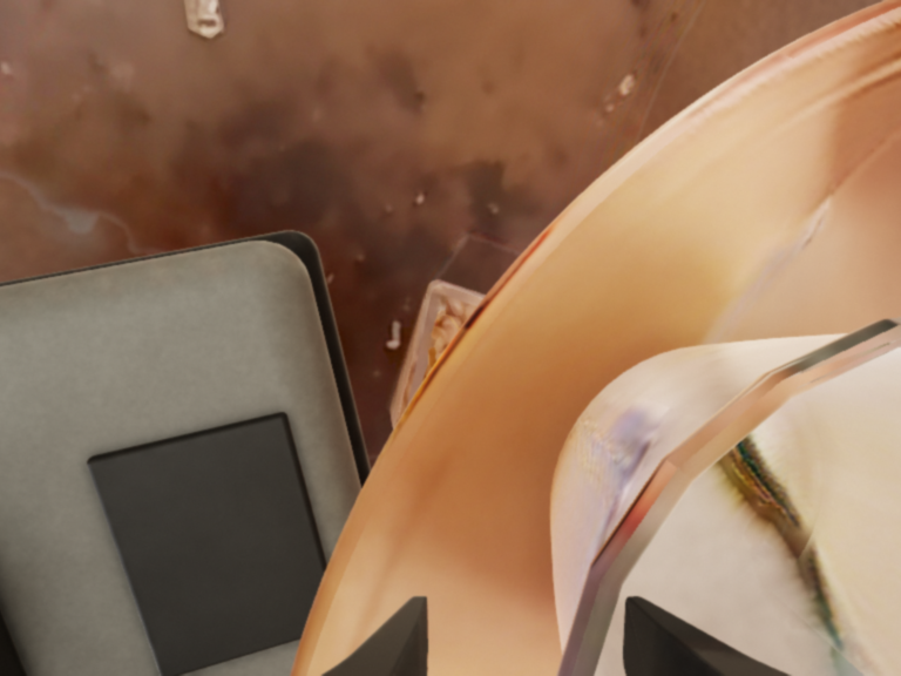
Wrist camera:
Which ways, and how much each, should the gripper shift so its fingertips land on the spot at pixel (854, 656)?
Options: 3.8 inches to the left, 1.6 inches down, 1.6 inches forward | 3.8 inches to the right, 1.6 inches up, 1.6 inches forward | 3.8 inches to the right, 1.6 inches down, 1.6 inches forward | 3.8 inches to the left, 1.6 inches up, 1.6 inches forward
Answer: 3.8 inches to the right, 1.6 inches down, 1.6 inches forward
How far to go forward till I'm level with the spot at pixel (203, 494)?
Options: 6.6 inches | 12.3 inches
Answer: 12.3 inches
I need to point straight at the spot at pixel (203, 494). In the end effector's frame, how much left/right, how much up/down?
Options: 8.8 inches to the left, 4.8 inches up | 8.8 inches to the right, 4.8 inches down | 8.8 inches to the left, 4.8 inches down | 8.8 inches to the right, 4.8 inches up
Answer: 8.8 inches to the left, 4.8 inches down
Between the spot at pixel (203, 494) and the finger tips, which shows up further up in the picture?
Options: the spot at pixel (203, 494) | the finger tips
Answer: the spot at pixel (203, 494)
